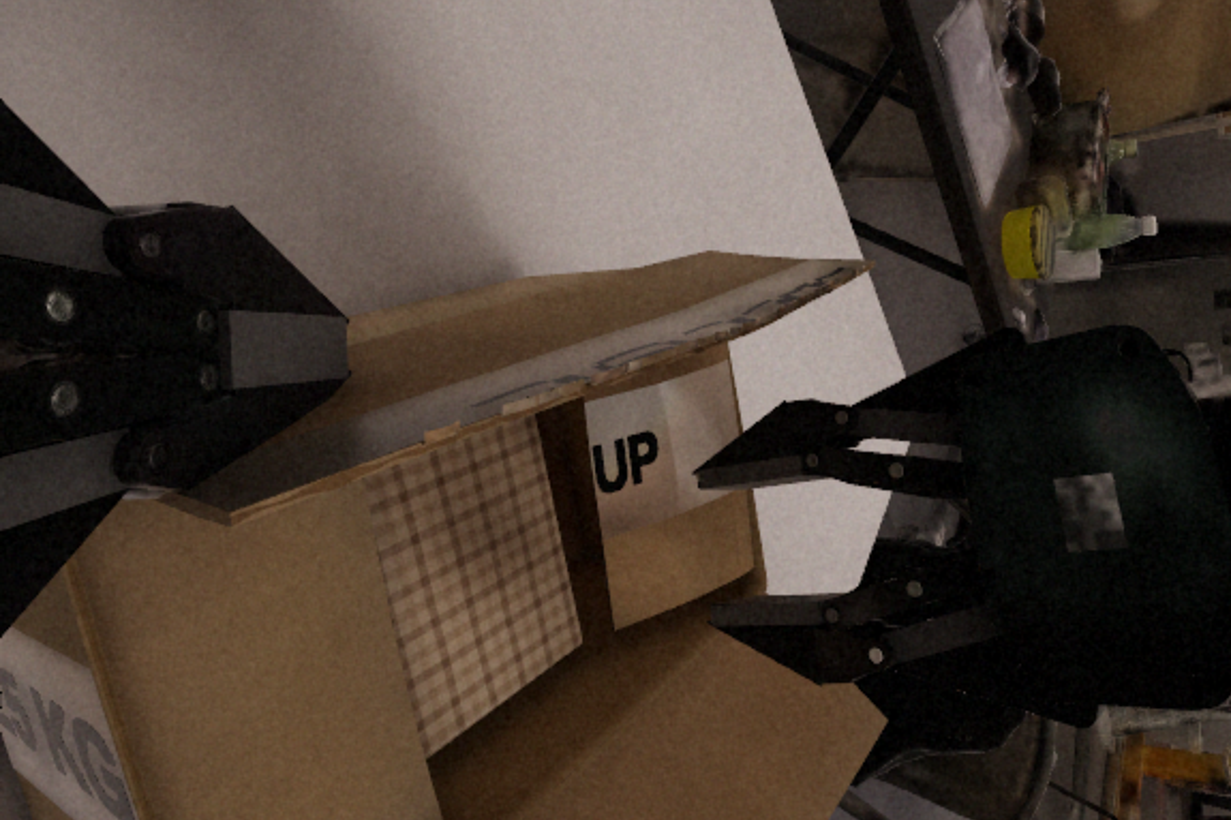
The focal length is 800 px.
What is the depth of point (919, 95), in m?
1.034
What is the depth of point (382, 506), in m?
0.234
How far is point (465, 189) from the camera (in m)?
0.341
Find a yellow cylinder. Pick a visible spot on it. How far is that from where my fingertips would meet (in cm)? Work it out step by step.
Where the fingertips would meet: at (278, 350), depth ≈ 15.8 cm
Yellow cylinder: at (1024, 234), depth ≈ 120.5 cm
Ahead = object depth - fingertip depth = 120.5 - 15.8 = 104.7 cm
Right of the fingertips ≈ 59.0 cm
Down from the fingertips ≈ -17.2 cm
Distance = sqrt(ahead^2 + right^2 + down^2) = sqrt(104.7^2 + 59.0^2 + (-17.2)^2) = 121.4 cm
